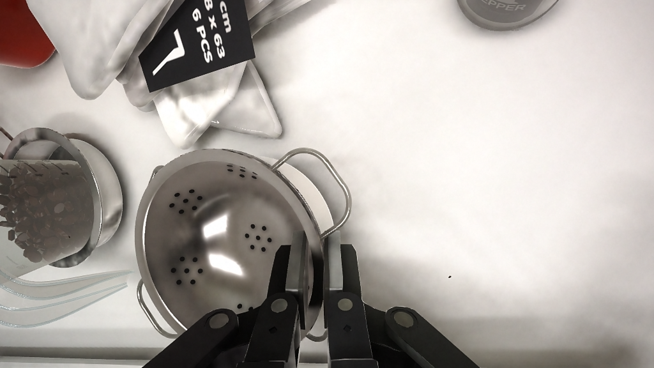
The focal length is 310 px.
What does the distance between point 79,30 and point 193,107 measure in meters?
0.059

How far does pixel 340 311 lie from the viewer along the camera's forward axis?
0.100 m

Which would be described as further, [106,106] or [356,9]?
[106,106]

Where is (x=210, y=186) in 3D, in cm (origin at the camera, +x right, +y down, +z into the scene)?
(-6.1, 0.2, 16.1)

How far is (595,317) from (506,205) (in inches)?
2.71

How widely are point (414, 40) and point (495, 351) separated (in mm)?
172

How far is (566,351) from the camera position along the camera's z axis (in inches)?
6.24

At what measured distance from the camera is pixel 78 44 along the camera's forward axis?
0.152m

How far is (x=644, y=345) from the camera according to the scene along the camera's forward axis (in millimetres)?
148

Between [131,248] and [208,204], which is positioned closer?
[208,204]

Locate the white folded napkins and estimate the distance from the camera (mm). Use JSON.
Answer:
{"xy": [209, 87], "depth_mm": 170}

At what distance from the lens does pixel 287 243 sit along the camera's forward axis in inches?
6.46

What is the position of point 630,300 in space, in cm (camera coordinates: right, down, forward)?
(14.5, 5.5, 14.7)

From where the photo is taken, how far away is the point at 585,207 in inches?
5.79

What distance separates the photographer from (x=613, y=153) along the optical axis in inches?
5.54

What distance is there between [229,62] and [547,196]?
0.164 meters

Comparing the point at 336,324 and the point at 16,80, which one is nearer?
the point at 336,324

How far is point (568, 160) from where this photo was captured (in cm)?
14.6

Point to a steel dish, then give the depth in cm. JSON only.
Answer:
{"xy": [98, 181], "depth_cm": 21.3}
